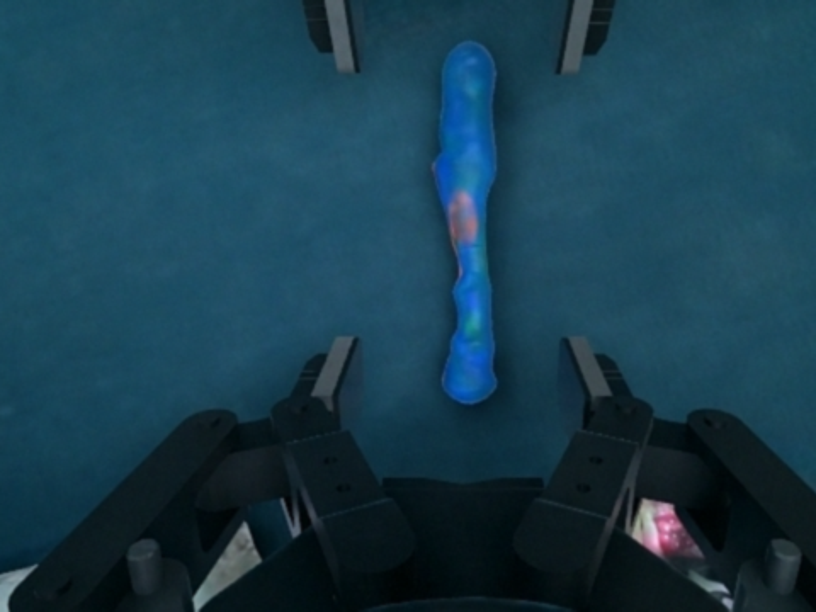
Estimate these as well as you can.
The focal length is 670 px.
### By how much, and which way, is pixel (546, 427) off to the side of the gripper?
31mm right.

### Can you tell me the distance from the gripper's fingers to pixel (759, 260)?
126mm.

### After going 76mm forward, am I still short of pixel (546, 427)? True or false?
False.

